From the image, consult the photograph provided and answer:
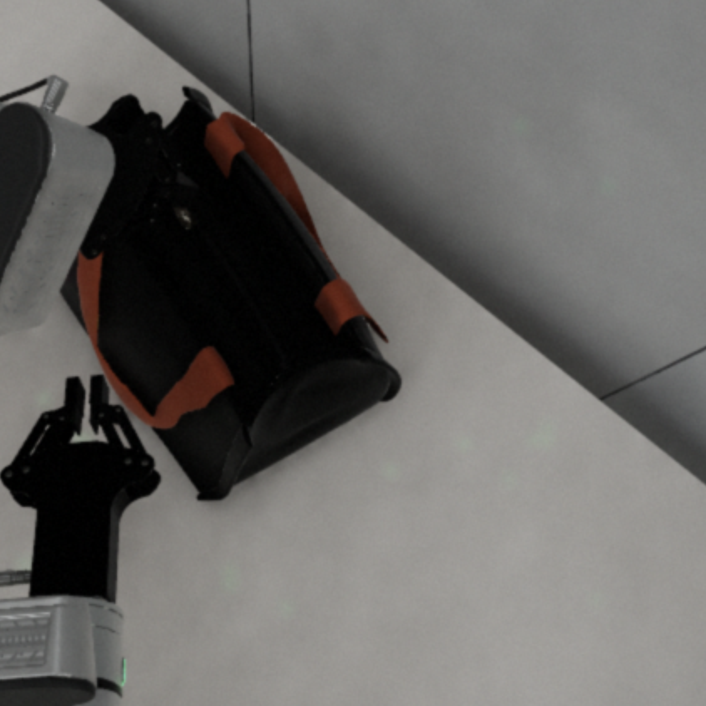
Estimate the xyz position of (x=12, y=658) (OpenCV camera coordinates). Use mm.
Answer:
(-144, 129, 396)

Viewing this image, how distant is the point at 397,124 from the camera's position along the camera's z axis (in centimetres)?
71.3

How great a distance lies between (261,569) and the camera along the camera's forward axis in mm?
736

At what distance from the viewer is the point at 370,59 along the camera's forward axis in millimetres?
656

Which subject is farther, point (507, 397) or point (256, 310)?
point (507, 397)

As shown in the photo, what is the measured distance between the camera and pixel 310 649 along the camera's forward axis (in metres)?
0.73

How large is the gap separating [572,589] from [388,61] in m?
0.42

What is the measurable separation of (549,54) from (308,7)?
7.69 inches

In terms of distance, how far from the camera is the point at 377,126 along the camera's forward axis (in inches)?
29.01

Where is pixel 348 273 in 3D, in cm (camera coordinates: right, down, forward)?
(-0.4, -6.5, 79.0)

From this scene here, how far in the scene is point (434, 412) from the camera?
0.77 meters

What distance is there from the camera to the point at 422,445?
2.513 ft

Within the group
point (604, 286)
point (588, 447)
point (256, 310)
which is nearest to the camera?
point (256, 310)

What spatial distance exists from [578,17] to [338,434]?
14.92 inches

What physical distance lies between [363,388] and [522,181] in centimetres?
18.0

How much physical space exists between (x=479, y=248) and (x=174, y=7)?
0.33m

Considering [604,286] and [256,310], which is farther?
[604,286]

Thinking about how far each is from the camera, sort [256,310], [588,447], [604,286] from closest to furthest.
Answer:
1. [256,310]
2. [604,286]
3. [588,447]

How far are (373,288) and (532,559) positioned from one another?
247 millimetres

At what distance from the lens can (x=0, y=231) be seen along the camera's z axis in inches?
13.56

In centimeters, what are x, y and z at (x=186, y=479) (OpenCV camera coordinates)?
(-13.1, 9.9, 74.5)

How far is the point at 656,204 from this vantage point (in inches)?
23.07
